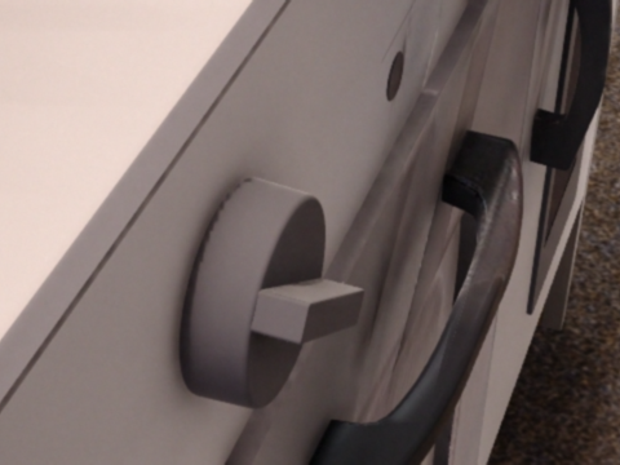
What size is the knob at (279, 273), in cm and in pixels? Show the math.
Actual size ~ 3.7 cm
Endpoints: (246, 407), (300, 191)
Apparent size = sqrt((300 - 246)**2 + (407 - 191)**2) = 223 px
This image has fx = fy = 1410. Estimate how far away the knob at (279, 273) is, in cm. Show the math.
Depth = focal length * actual size / apparent size = 1410 * 3.7 / 223 = 23.4 cm
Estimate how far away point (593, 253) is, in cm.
100.1
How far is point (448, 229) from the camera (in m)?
0.417
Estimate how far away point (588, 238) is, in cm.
101.3
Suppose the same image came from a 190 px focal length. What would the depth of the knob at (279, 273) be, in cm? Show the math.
Depth = focal length * actual size / apparent size = 190 * 3.7 / 223 = 3.2 cm
